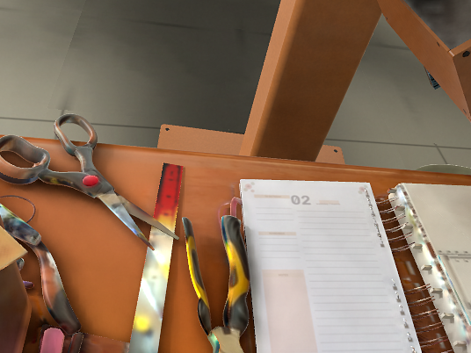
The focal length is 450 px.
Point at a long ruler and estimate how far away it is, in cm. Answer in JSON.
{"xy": [150, 320], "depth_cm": 40.0}
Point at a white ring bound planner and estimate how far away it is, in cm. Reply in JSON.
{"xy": [304, 226], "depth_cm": 48.9}
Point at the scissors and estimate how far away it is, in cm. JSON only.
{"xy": [85, 178], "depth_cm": 48.6}
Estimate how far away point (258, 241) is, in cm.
47.1
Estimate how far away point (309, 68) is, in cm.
77.5
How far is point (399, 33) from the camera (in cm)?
42.5
